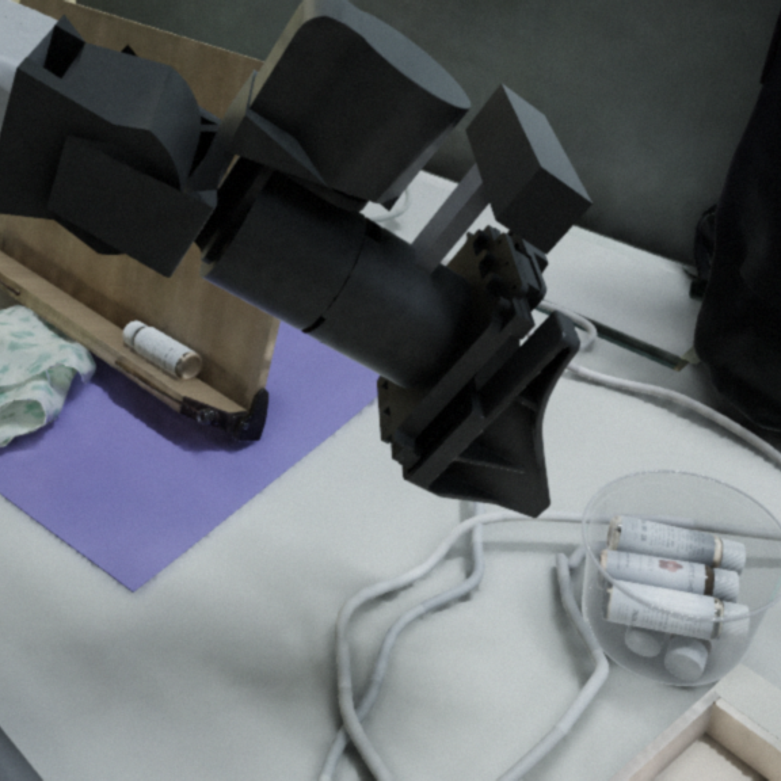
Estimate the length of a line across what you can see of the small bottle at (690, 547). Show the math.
Physical span ≈ 8.0 cm
Edge pixels: (607, 531), (745, 558)
Span in the image = √((745 − 607)² + (558 − 531)²) = 141 px
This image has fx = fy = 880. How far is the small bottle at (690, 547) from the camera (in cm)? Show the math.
Depth = focal length × physical span / span in the image = 880 × 8.0 / 141 = 49.9 cm
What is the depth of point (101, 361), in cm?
75.8
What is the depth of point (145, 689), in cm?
50.4
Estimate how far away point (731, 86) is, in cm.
78.9
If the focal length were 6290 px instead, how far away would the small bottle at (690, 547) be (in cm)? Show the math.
Depth = focal length × physical span / span in the image = 6290 × 8.0 / 141 = 356.9 cm
